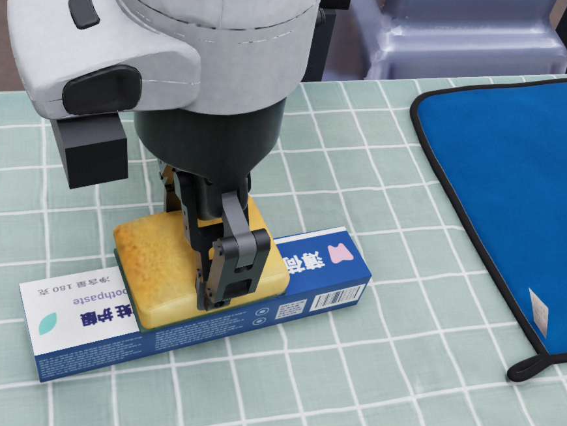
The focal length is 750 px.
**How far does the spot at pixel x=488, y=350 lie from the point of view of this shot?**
About 0.537 m

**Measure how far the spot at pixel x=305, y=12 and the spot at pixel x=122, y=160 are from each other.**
About 0.098 m

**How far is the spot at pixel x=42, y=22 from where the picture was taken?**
About 0.308 m

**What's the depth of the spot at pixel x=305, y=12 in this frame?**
About 0.304 m

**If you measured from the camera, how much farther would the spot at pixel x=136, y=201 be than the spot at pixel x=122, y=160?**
About 0.264 m

